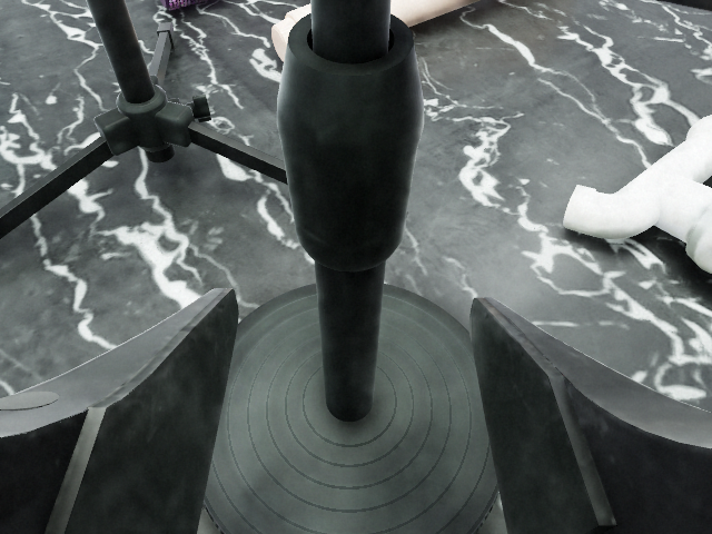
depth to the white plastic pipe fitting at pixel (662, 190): 24.4 cm
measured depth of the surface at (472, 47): 35.3 cm
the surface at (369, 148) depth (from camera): 8.4 cm
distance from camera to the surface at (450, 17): 37.4 cm
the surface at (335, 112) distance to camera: 8.1 cm
